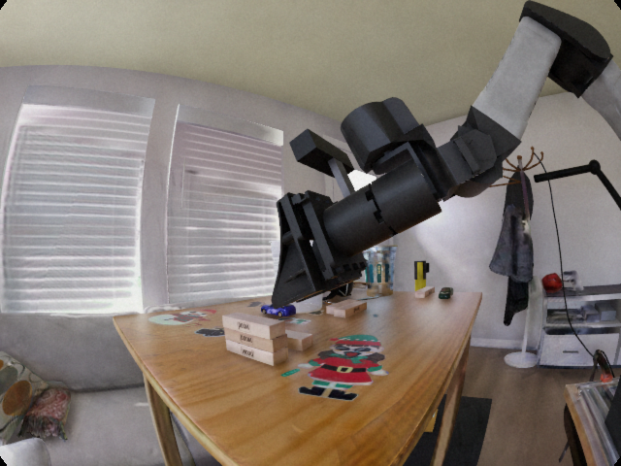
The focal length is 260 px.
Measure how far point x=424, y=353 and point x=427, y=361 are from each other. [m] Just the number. 0.021
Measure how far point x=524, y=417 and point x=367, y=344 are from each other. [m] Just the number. 1.628
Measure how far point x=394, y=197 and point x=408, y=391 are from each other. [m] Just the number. 0.162
